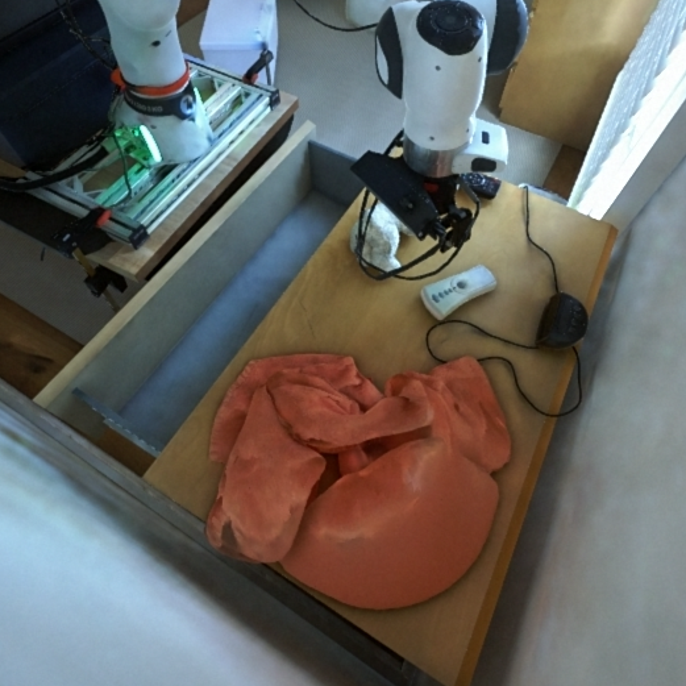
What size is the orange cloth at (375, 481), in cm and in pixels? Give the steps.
Real size ≈ 36.2 cm
Opposite edges: (220, 480), (496, 483)
Apparent size = √((496 - 220)² + (483 - 480)²) = 276 px
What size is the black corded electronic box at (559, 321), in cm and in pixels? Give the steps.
Real size ≈ 7.5 cm
Opposite edges: (541, 315), (586, 330)
Apparent size = √((586 - 541)² + (330 - 315)²) = 47 px
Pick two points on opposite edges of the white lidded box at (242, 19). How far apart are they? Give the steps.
Real size ≈ 31.6 cm
Opposite edges: (205, 19), (273, 19)
Apparent size = 273 - 205 = 68 px
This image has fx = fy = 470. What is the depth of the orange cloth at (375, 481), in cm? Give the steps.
Depth = focal length × real size / apparent size = 470 × 36.2 / 276 = 61.6 cm
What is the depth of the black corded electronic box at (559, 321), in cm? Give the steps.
Depth = focal length × real size / apparent size = 470 × 7.5 / 47 = 75.0 cm
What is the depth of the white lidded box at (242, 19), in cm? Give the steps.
Depth = focal length × real size / apparent size = 470 × 31.6 / 68 = 218.4 cm
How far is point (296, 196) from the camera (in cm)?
120.5
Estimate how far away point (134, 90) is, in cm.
83.0
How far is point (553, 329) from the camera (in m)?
0.75
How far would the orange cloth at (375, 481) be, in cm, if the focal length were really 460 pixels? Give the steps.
Depth = focal length × real size / apparent size = 460 × 36.2 / 276 = 60.3 cm
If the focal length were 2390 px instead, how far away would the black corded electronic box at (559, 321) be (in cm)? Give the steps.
Depth = focal length × real size / apparent size = 2390 × 7.5 / 47 = 381.4 cm
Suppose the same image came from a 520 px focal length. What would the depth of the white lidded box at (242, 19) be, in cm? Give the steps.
Depth = focal length × real size / apparent size = 520 × 31.6 / 68 = 241.6 cm
